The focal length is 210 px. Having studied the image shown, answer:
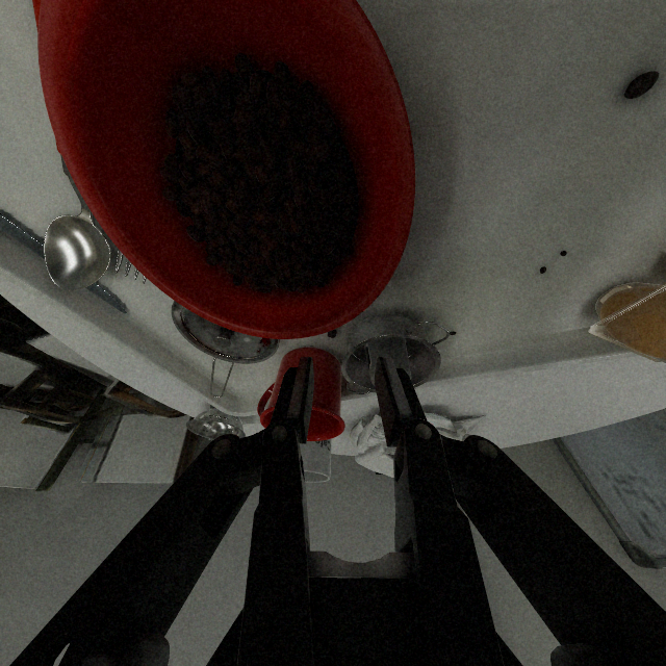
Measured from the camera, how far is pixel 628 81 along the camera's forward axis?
104 mm

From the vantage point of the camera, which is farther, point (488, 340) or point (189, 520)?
point (488, 340)

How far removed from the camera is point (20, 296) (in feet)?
0.74

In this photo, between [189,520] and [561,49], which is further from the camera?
[561,49]

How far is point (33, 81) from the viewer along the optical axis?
113mm

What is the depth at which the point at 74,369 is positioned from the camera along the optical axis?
0.93 m

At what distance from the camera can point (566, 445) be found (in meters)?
0.63

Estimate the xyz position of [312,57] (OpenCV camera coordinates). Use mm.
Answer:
(-8, -110, 82)

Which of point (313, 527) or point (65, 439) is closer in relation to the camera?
point (313, 527)

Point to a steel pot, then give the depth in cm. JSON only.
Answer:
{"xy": [385, 327], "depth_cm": 19.2}

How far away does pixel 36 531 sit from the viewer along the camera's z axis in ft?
2.88

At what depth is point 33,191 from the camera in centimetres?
15.0

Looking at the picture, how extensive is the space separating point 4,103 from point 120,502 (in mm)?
1339

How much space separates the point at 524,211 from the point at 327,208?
0.460 ft

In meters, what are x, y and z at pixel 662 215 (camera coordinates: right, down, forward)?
(0.228, -0.081, 0.142)

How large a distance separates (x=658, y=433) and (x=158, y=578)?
3.758 ft

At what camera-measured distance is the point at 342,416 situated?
0.40 metres

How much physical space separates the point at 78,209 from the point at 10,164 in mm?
36
